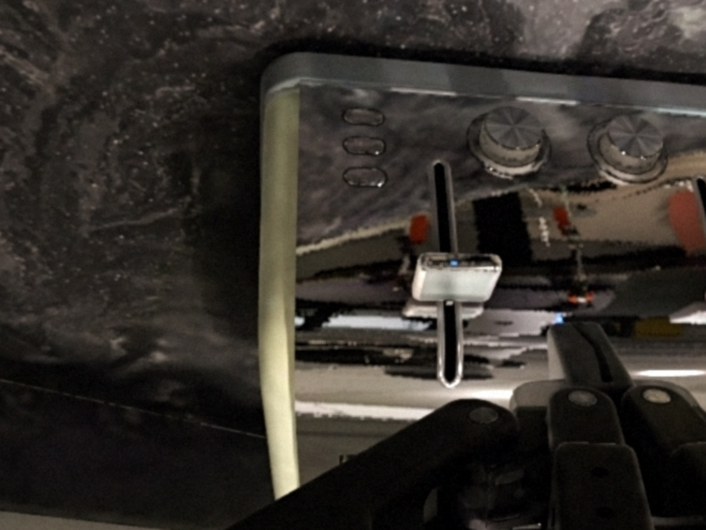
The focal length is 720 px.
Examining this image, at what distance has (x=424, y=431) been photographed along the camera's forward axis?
115 mm

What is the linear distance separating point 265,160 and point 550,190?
122 millimetres

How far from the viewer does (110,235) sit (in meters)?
0.471

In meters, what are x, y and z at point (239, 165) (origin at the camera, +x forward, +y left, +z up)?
(0.418, 0.058, 0.052)

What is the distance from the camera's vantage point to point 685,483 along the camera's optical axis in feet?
0.310

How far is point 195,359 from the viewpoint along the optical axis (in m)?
0.604

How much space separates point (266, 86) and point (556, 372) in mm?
228

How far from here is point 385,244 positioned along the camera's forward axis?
11.33 inches

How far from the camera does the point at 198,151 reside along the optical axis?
1.345 feet

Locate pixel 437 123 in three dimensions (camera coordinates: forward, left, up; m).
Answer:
(0.323, -0.039, 0.061)

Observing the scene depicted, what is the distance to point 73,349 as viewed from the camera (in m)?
0.589

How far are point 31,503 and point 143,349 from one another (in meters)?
0.146

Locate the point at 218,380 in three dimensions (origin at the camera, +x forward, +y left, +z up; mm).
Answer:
(636, 110, -101)

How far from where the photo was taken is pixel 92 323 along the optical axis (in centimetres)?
55.7

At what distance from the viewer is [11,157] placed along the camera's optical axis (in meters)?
0.418

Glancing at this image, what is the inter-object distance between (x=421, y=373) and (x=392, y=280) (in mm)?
38
